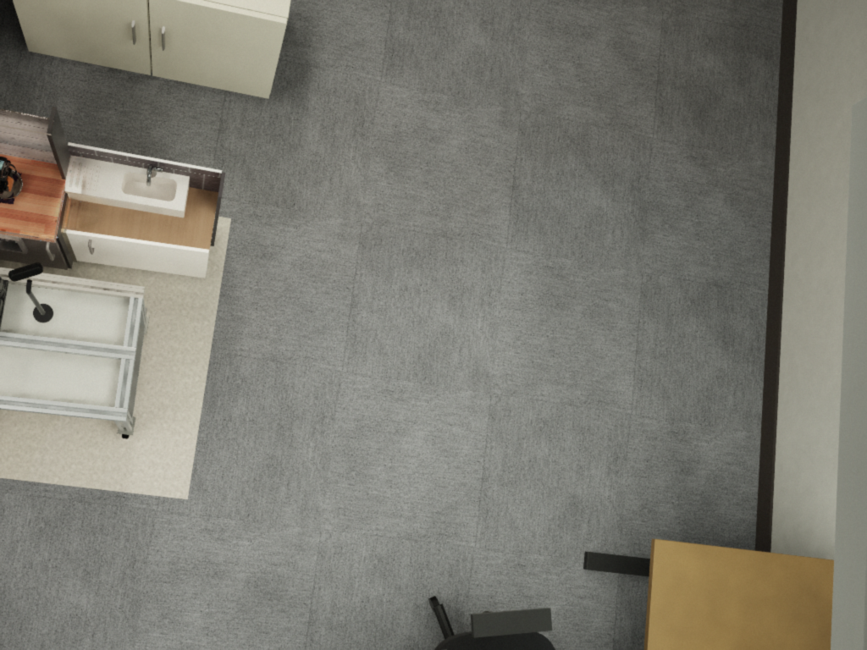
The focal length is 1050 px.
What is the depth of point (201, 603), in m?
3.787
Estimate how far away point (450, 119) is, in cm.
432.5
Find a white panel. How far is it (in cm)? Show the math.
Location: (93, 246)
Edge pixels: (71, 244), (207, 264)
Apparent span = sqrt((207 - 71)^2 + (264 - 244)^2) = 137 px
Physical span: about 46.1 cm
Distance = focal length * physical span / apparent span = 1050 * 46.1 / 137 = 353.3 cm
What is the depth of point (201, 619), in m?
3.778
